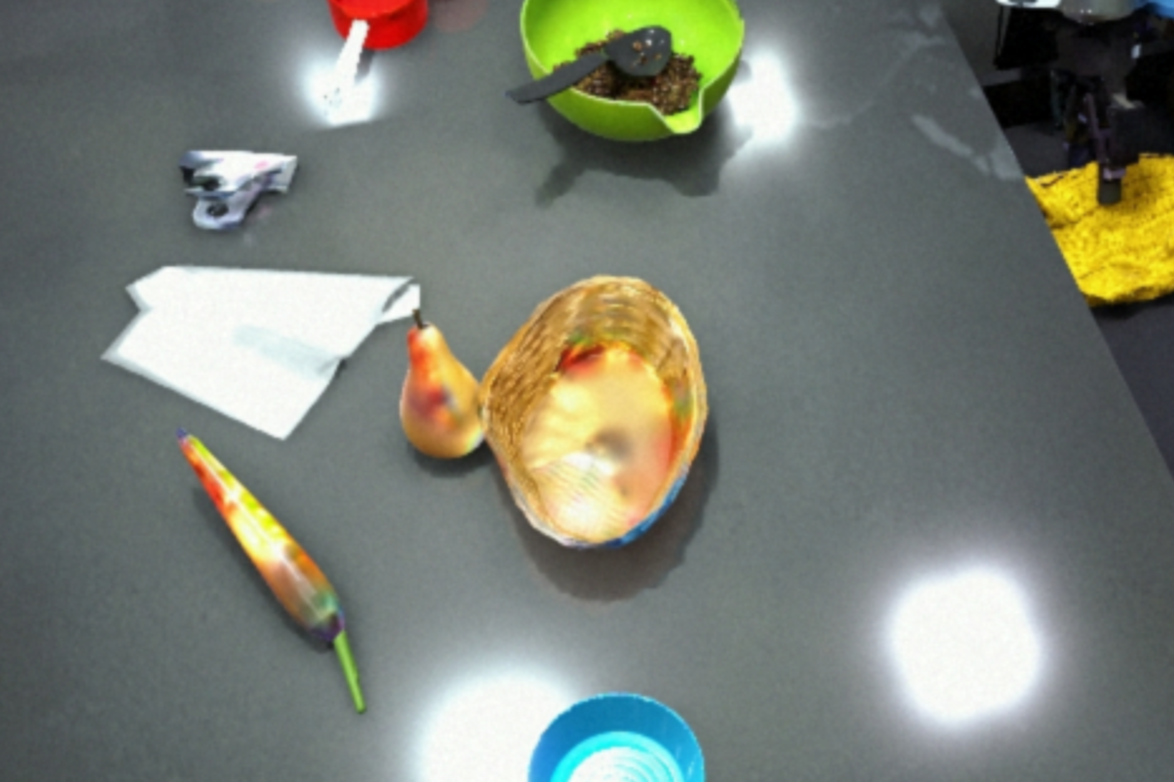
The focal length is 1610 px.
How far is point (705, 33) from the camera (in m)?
1.425
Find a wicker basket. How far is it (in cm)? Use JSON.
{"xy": [592, 458], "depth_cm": 122.9}
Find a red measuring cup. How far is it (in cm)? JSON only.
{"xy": [365, 16], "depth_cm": 139.2}
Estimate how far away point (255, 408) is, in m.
1.235
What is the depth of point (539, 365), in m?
1.245
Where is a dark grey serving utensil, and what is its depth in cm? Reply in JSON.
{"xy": [569, 76], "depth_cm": 130.9}
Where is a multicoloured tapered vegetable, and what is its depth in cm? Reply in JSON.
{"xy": [305, 609], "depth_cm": 112.2}
